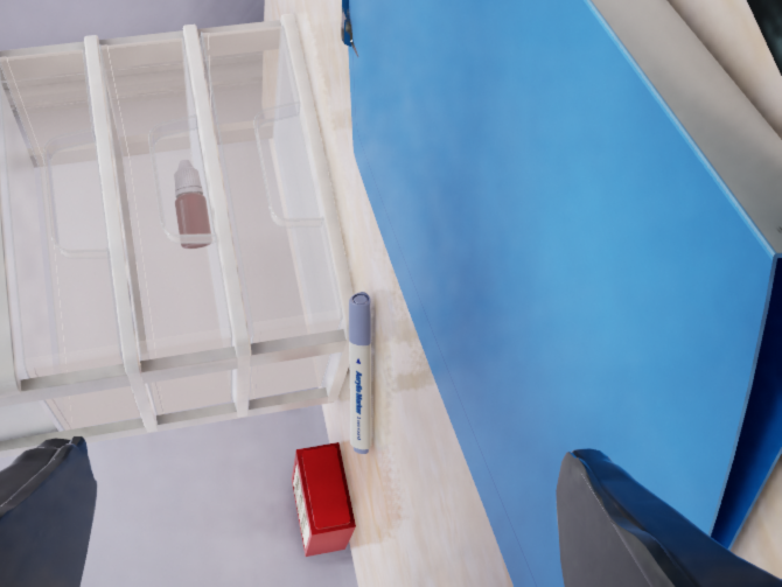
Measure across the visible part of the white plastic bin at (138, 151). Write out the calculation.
True size ≈ 26.5 cm
Opposite edges: (113, 38), (154, 431)
Apparent size = √((154 - 113)² + (431 - 38)²) = 395 px
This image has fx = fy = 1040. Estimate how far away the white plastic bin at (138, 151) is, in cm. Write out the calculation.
Distance from the camera = focal length × true size / apparent size = 1040 × 26.5 / 395 = 69.8 cm
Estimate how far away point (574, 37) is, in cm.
20.8
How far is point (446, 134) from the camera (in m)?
0.334
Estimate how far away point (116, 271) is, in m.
0.618
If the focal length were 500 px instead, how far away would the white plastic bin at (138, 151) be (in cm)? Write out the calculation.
Distance from the camera = focal length × true size / apparent size = 500 × 26.5 / 395 = 33.5 cm
